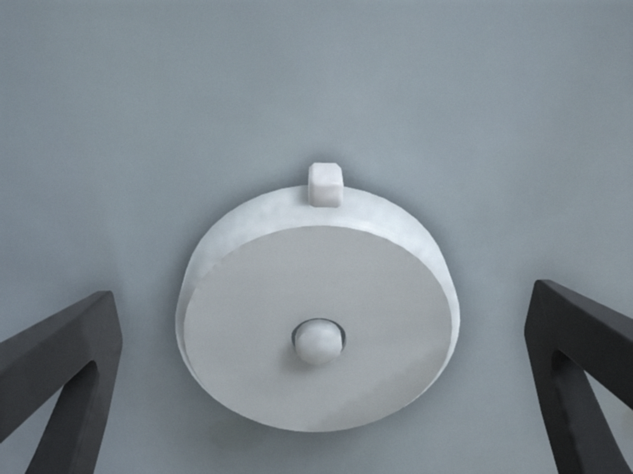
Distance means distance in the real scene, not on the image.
How distant is point (224, 310) from point (75, 411)? My estimate is 1.3 in.
Please tell me the depth of point (75, 411) as seen from the camera. About 4.5 in from the camera.
What's the camera's distance to the white tape measure at (324, 242)? Its depth is about 4.4 in.
Is point (341, 387) more distant from the camera than 3 in? Write 1 for yes and 0 for no. 1
Find the depth of point (399, 226). Looks like 4.5 in.
